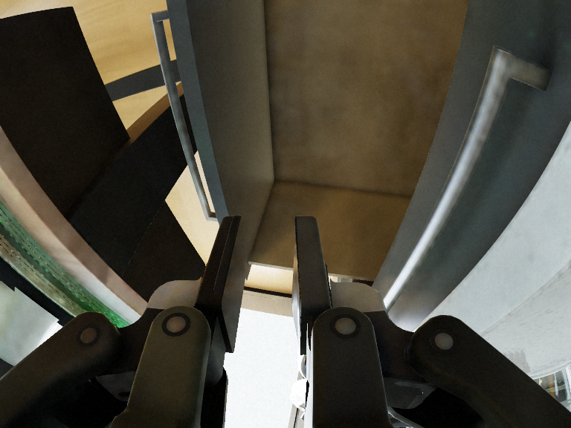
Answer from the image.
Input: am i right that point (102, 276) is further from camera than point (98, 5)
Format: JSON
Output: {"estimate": false}
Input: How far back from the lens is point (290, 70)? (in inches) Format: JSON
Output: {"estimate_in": 19.6}
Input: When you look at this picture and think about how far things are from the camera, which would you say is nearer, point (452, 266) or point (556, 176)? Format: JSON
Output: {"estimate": "point (556, 176)"}
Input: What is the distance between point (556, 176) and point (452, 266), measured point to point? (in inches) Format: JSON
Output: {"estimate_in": 5.1}
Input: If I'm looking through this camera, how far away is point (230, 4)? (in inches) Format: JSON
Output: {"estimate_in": 11.0}
